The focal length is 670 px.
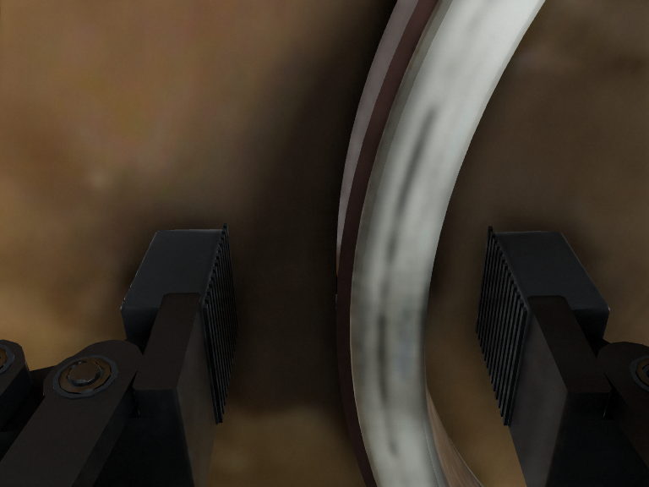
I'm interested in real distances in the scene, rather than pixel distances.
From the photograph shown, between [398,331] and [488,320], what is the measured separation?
16 mm

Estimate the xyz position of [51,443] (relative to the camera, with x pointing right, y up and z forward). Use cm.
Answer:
(-2.2, -1.6, 5.4)

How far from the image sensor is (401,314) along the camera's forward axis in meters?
0.074

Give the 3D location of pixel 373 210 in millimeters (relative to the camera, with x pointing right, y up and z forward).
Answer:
(5, 3, 70)

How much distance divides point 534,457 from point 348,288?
0.026m

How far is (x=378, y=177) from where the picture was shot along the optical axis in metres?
0.068

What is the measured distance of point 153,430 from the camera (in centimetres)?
6.1

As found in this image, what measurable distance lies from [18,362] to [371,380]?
0.038m

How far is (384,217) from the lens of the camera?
0.228 ft

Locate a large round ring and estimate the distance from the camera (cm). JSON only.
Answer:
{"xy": [415, 161], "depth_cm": 6.7}

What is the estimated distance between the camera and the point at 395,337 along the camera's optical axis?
2.97 inches

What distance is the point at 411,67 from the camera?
64 millimetres

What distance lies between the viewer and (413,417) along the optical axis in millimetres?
80

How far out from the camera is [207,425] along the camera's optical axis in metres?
0.073

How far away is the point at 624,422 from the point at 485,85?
0.033m

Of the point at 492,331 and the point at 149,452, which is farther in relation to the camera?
the point at 492,331

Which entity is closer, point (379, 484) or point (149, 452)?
point (149, 452)
